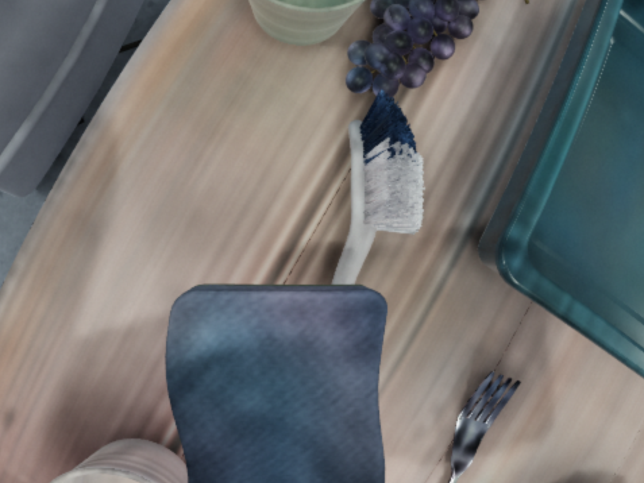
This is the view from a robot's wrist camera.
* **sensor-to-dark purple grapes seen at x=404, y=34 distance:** 29.7 centimeters
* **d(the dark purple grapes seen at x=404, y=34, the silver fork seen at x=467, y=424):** 24.6 centimeters
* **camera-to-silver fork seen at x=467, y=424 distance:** 32.4 centimeters
